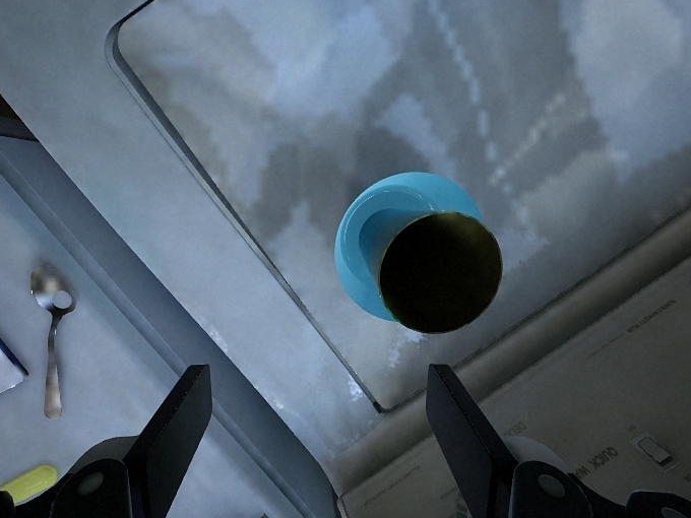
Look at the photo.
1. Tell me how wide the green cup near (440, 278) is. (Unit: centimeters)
7.9 cm
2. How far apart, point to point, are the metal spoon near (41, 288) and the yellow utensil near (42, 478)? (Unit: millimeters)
192 mm
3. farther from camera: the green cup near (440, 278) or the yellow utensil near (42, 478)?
the yellow utensil
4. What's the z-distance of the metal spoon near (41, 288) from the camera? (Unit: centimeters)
24.6 cm
